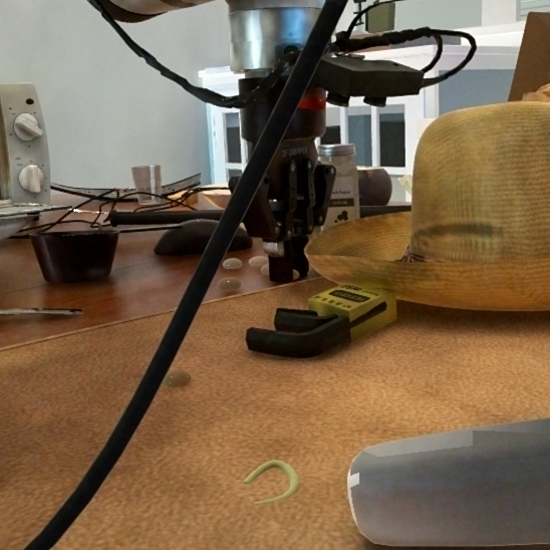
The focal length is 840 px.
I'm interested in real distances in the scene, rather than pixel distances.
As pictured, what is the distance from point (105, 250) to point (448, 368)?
40.9 cm

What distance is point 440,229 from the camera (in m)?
0.654

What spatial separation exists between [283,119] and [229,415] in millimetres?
277

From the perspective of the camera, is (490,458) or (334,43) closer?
(490,458)

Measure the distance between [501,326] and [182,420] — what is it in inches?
9.76

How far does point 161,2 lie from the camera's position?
0.663 meters

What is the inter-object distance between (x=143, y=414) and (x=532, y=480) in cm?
14.6

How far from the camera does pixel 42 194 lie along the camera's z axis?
125.7 centimetres

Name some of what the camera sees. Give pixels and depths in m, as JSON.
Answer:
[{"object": "dark measuring cup", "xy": [79, 267], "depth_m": 0.779}, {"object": "straw hat", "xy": [490, 233], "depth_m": 0.624}]

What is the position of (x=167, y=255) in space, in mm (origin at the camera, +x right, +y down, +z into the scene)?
(-116, -21, 910)

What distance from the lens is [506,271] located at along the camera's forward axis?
0.544 meters

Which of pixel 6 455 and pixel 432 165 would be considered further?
pixel 432 165

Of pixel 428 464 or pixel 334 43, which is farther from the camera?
pixel 334 43

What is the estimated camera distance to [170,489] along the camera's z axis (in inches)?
13.60

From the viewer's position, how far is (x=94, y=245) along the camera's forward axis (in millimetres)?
778

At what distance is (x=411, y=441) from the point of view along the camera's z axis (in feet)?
0.968

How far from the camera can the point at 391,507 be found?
0.282 metres

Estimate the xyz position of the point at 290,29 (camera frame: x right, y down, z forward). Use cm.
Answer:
(1.2, -19.7, 67.8)
